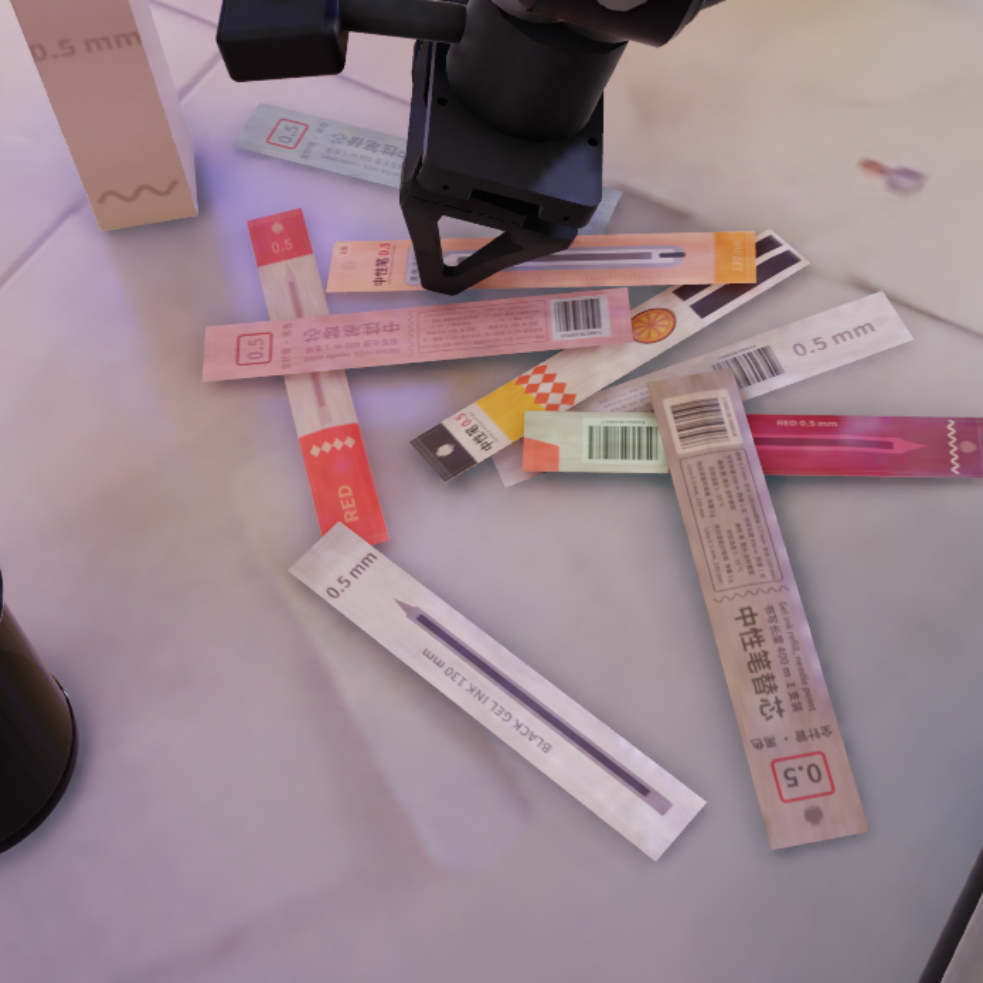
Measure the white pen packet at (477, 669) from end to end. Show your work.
True size ≈ 17.3 cm
Opposite edges: (316, 542), (681, 831)
Size in pixels = √((681 − 316)² + (831 − 542)²) = 466 px
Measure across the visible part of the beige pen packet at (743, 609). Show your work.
True size ≈ 3.4 cm
Opposite edges: (709, 619), (800, 595)
Size in pixels = √((800 − 709)² + (619 − 595)²) = 94 px
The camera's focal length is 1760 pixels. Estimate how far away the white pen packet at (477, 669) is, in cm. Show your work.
Distance from the camera = focal length × true size ÷ size in pixels = 1760 × 17.3 ÷ 466 = 65.3 cm
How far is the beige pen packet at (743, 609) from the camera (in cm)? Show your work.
Distance from the camera = focal length × true size ÷ size in pixels = 1760 × 3.4 ÷ 94 = 63.7 cm
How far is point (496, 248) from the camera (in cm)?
68.2
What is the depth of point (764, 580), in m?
0.629
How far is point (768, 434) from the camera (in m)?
0.665
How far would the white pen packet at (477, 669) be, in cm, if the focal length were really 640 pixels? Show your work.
Distance from the camera = focal length × true size ÷ size in pixels = 640 × 17.3 ÷ 466 = 23.8 cm
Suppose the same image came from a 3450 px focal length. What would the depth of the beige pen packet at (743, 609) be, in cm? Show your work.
Distance from the camera = focal length × true size ÷ size in pixels = 3450 × 3.4 ÷ 94 = 124.8 cm
